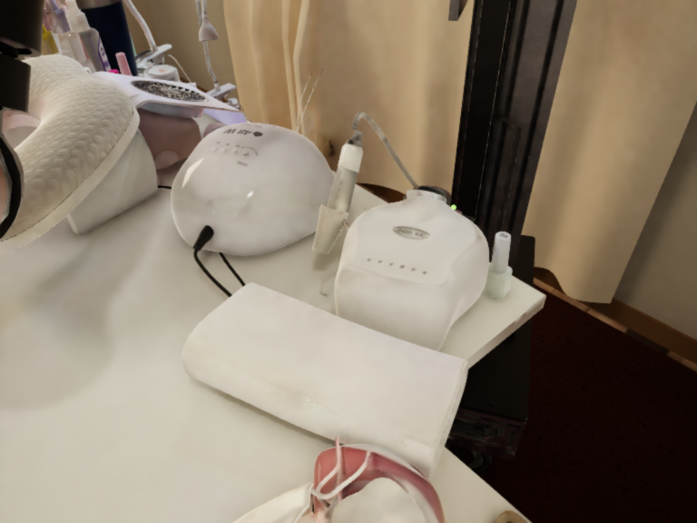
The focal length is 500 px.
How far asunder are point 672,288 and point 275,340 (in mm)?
1286

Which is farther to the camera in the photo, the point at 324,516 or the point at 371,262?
the point at 371,262

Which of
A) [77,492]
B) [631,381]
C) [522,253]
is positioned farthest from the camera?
[631,381]

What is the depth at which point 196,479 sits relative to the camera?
0.362 metres

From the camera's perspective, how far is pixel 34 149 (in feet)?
1.728

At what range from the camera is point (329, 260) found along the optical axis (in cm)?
54.6

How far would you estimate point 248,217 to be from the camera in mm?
524

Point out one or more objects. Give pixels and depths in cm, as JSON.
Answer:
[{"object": "drill handpiece", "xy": [346, 158], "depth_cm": 47.8}, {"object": "white rectangular slab", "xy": [388, 401], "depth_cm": 35.1}, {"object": "polish bottle", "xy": [498, 274], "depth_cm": 47.4}, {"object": "white nail drill machine", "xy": [427, 241], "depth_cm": 43.3}, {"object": "white uv nail lamp", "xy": [259, 188], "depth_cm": 52.7}]

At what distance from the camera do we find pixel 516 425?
2.783 ft

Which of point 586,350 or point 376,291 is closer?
point 376,291

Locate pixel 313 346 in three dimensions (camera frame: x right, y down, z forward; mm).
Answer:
(-27, 66, 384)

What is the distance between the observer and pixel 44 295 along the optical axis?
1.701 feet

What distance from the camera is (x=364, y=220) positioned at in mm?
461

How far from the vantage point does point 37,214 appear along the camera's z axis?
49.4 centimetres

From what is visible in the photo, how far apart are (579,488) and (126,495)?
41.60 inches

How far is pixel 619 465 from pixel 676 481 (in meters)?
0.116

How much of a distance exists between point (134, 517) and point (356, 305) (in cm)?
22.5

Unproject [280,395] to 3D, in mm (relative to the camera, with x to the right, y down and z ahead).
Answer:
(-50, 98, 363)
